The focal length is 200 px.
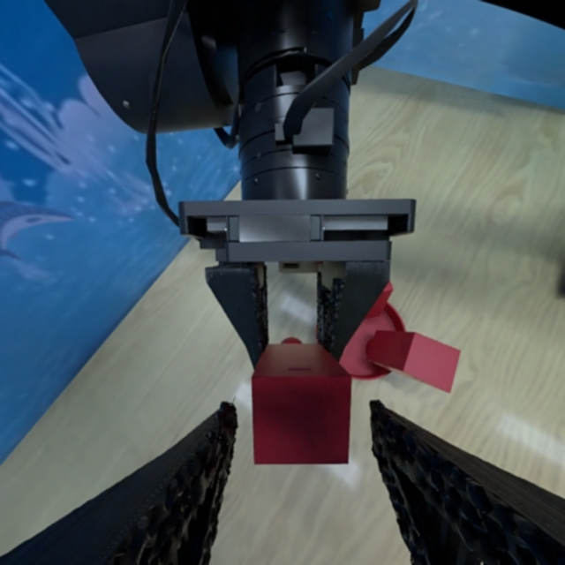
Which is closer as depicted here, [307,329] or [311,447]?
[311,447]

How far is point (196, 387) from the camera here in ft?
0.901

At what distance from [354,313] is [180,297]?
0.297m

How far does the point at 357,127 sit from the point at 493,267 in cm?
31.6

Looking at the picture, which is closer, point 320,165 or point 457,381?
point 320,165

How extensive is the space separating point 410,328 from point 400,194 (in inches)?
8.11

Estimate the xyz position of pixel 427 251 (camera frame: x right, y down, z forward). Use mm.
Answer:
(203, -44, 284)

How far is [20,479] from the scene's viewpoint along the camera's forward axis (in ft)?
0.892

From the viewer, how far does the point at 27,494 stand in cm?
26.5

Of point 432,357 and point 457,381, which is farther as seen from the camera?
point 457,381

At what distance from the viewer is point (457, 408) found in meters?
0.225

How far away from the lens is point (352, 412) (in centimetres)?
23.9

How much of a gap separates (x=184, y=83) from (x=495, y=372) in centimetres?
37.4

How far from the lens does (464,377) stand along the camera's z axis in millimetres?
233

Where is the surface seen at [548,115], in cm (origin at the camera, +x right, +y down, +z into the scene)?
(42.0, -26.4, 32.1)

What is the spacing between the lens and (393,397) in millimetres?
237

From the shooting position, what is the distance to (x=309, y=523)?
0.704 feet

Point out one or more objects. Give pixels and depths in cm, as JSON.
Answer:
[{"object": "red leg", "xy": [282, 394], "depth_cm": 7.1}]
